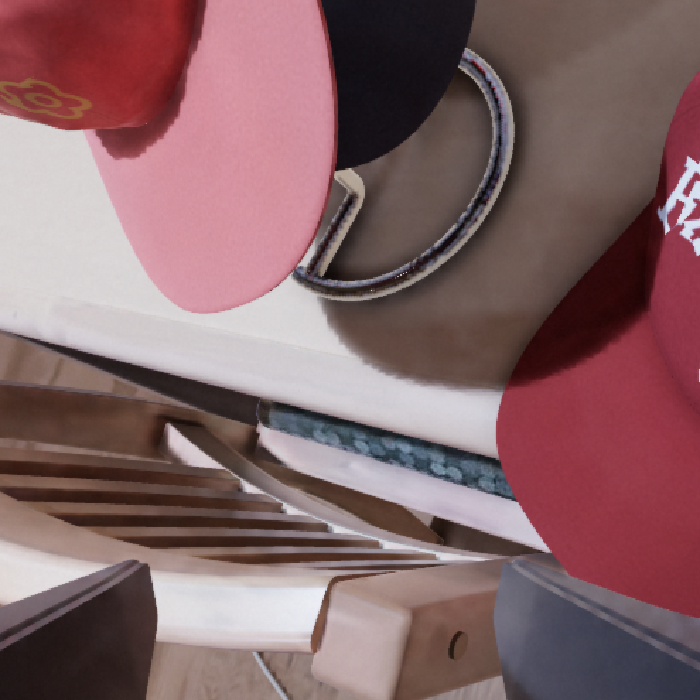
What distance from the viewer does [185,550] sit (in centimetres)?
43.1

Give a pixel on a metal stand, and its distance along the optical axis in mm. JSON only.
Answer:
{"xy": [482, 195], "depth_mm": 412}

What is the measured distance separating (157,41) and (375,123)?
98mm

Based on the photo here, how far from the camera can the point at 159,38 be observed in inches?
10.45

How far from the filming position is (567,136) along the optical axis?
411 millimetres

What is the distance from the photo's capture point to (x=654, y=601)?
0.31 metres

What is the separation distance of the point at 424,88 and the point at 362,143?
0.104ft

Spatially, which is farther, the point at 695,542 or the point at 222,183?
the point at 695,542

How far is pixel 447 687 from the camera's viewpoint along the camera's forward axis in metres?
0.30

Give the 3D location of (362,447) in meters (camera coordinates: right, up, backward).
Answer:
(0.011, -0.084, -0.789)

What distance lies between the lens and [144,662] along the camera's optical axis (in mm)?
111

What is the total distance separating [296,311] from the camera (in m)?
0.46

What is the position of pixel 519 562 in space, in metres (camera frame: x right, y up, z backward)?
(0.021, -0.026, -0.112)

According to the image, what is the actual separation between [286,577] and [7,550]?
13.0 cm

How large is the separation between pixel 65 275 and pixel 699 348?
1.271 ft

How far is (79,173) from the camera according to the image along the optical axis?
1.919 feet

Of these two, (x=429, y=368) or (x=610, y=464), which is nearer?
(x=610, y=464)

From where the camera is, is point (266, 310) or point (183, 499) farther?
point (183, 499)
